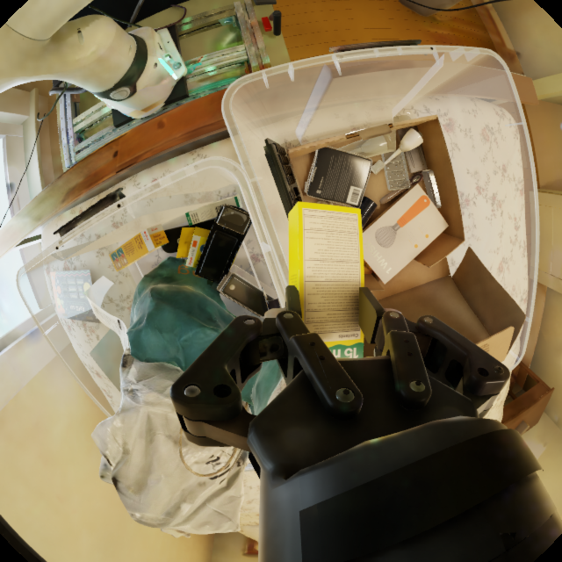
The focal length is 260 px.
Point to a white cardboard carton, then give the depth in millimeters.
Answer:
(420,222), 465 millimeters

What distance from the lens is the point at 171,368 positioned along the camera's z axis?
0.313m

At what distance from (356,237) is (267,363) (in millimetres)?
254

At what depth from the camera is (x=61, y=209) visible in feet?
1.329

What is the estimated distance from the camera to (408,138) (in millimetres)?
406

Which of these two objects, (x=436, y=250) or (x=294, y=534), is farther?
(x=436, y=250)

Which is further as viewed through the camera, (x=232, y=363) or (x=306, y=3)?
(x=306, y=3)

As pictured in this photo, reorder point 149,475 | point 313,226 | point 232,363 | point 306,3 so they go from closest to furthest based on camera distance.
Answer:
point 232,363 < point 313,226 < point 149,475 < point 306,3

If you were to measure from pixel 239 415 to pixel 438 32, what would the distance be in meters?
1.997

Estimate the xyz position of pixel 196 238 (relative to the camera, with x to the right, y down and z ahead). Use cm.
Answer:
(-15.3, -7.7, 44.8)

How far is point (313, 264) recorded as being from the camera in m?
0.158

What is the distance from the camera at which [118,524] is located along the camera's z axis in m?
0.636

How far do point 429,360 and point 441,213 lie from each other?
47.6cm

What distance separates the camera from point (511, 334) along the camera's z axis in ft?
0.973

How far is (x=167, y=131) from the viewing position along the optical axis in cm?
36.4

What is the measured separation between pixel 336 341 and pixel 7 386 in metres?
1.011

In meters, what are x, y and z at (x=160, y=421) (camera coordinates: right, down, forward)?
(-0.145, 0.170, 0.258)

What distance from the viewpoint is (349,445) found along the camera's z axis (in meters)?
0.061
